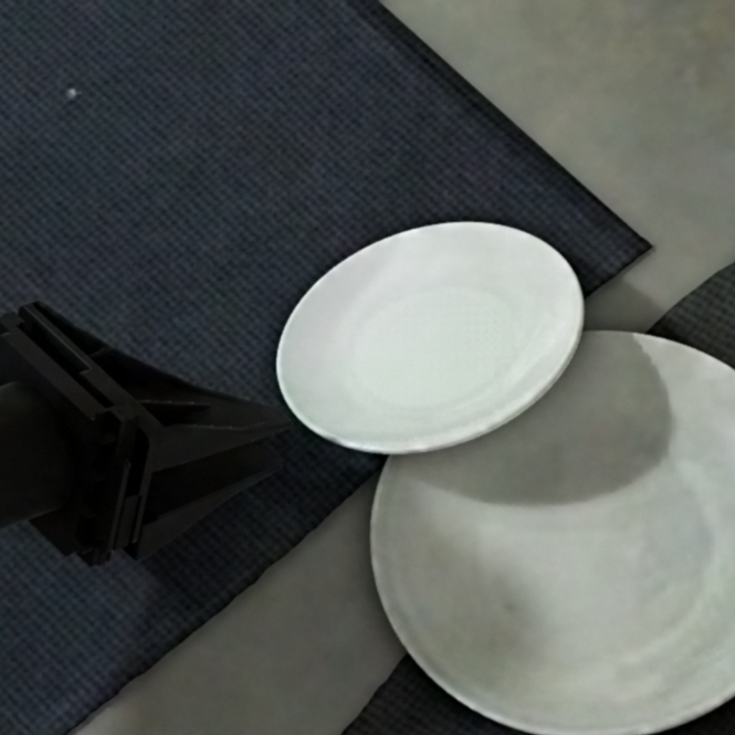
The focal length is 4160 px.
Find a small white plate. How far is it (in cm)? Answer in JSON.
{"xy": [410, 359], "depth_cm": 183.8}
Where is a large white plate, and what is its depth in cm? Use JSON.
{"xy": [711, 543], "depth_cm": 180.0}
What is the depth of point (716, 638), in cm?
177.4
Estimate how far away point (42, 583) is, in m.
1.827
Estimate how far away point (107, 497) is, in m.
1.738
